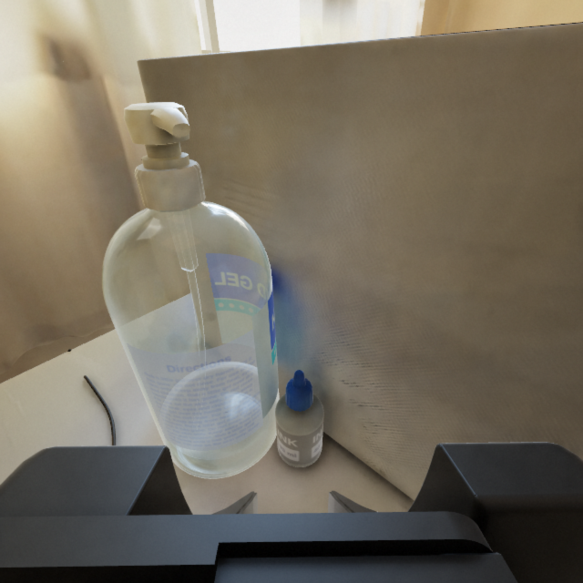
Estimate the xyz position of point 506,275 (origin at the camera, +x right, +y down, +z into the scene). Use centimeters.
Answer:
(8.2, -0.6, 12.3)

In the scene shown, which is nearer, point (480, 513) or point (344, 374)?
point (480, 513)

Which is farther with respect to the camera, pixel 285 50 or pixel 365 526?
pixel 285 50

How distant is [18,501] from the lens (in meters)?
0.038

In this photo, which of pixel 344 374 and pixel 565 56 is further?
pixel 344 374

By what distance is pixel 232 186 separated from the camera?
211mm

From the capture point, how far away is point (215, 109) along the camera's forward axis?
19.1 cm

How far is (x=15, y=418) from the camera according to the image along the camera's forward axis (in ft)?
0.958

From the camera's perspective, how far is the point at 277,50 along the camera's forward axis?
0.147m

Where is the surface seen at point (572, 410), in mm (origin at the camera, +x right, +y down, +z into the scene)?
(112, 47, 128)

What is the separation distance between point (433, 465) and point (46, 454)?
0.056 meters

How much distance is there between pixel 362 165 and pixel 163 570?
0.146 m

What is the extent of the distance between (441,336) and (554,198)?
73 millimetres

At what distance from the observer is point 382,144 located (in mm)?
133

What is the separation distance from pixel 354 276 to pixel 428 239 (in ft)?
0.152

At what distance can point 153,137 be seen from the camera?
14.2cm

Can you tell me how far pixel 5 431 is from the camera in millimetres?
281
